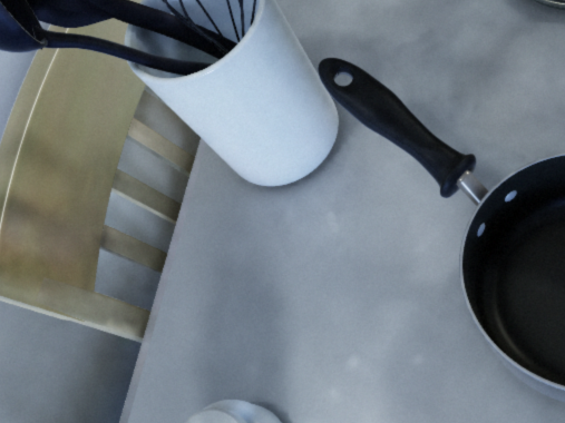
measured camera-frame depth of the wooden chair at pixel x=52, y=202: 0.559 metres
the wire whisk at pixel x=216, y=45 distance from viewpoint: 0.459 metres
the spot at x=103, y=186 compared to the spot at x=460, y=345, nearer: the spot at x=460, y=345
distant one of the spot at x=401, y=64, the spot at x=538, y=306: the spot at x=401, y=64
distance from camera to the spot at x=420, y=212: 0.520 metres
